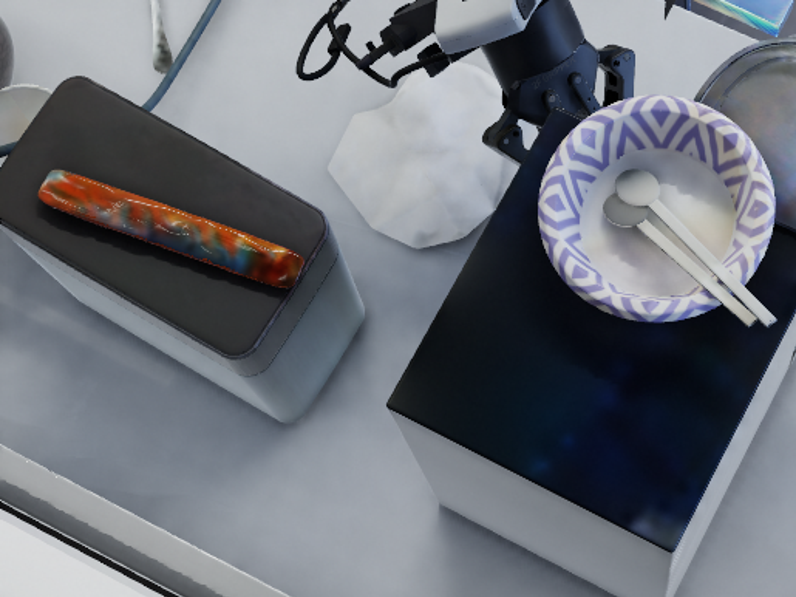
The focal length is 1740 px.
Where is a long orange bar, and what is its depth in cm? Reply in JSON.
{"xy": [274, 272], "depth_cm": 123.1}
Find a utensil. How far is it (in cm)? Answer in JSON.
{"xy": [634, 214], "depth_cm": 109.4}
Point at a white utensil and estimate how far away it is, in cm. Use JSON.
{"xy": [634, 184], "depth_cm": 110.4}
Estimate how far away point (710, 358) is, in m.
1.08
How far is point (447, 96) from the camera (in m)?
1.50
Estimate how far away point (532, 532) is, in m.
1.28
